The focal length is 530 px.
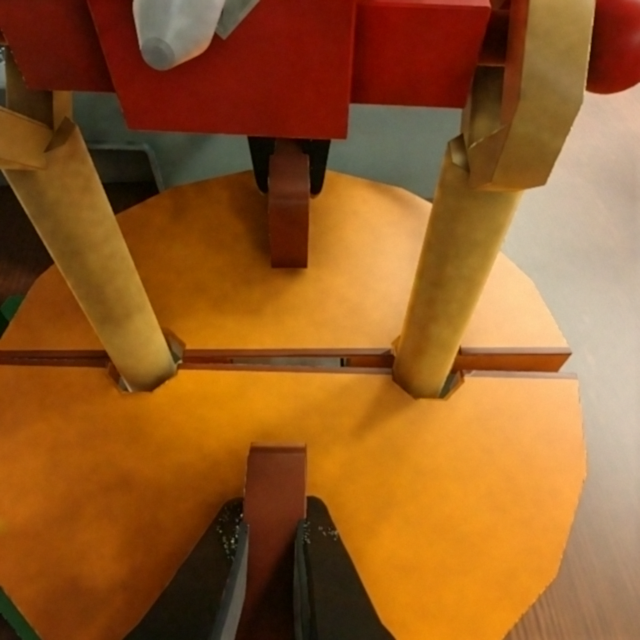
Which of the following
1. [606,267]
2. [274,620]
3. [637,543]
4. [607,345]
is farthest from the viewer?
[606,267]

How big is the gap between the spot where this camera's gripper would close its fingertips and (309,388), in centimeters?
3.7

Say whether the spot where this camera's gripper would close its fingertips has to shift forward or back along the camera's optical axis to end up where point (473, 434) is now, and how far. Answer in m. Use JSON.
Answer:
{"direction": "forward", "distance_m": 0.025}

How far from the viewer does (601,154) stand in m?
0.31

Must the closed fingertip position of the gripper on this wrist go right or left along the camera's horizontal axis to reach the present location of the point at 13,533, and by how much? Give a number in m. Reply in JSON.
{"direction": "left", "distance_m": 0.052}

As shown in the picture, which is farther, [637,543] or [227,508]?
[637,543]

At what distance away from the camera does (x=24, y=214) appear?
252 millimetres

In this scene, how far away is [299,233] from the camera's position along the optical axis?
0.442ft

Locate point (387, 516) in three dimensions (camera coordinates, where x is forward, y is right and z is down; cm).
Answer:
(10.8, 1.4, 4.0)

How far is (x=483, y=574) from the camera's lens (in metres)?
0.10

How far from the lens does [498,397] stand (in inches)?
4.93

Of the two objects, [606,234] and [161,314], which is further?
[606,234]

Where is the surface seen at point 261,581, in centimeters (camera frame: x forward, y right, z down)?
(7.8, -0.9, 3.8)

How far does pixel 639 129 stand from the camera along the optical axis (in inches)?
12.81

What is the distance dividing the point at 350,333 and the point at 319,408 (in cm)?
2.2

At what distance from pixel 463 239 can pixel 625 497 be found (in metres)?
0.16

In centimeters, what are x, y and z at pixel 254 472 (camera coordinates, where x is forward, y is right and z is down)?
(8.7, -1.1, 2.5)

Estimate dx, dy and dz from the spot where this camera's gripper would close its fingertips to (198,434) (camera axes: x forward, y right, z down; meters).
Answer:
(0.022, -0.019, -0.012)

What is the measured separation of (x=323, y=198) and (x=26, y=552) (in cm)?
11.7

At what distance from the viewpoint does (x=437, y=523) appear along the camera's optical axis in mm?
108

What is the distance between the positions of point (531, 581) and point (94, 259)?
0.332 ft

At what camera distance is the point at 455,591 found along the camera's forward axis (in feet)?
0.33

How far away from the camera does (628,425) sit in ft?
0.68

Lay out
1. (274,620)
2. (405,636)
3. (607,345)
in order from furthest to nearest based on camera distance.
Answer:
(607,345), (405,636), (274,620)

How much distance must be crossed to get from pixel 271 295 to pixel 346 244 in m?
0.03

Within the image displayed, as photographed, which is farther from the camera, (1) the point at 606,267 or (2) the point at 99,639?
(1) the point at 606,267

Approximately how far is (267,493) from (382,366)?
0.189 feet
